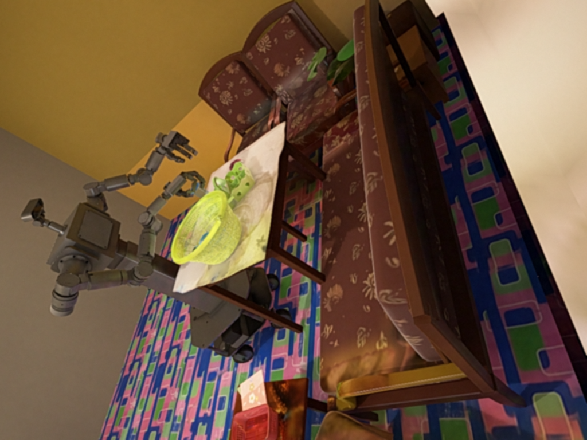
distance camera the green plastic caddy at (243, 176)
6.2 feet
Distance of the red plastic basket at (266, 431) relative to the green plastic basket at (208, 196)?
3.4 feet
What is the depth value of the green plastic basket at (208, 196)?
5.5 feet
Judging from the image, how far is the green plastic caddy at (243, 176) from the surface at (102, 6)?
6.7 feet
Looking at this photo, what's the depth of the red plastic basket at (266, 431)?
5.1 feet
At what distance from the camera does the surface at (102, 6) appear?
9.2 feet
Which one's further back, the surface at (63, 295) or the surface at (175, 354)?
The surface at (175, 354)
